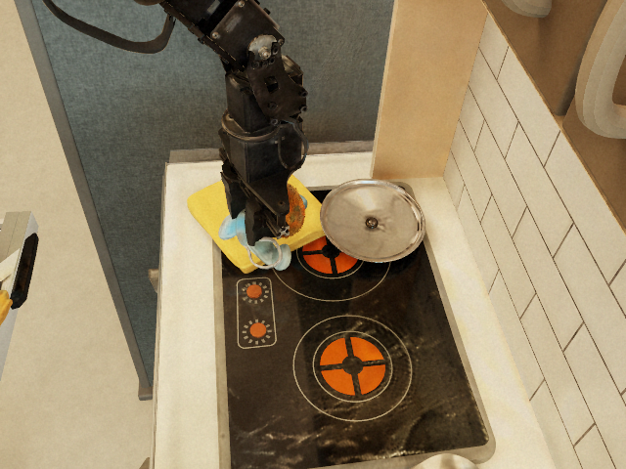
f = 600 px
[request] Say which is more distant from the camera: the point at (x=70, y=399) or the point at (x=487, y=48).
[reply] The point at (x=70, y=399).
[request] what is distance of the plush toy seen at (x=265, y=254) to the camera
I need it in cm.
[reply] 47.9 cm.
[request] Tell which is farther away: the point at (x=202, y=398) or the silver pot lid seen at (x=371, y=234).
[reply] The silver pot lid seen at (x=371, y=234).
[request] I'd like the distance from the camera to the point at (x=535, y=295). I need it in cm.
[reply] 43.5 cm.
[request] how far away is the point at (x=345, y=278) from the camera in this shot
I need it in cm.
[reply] 52.0 cm.
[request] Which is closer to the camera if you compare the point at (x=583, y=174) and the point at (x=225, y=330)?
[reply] The point at (x=583, y=174).
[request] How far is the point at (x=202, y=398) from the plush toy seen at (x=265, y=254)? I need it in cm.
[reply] 11.8 cm.
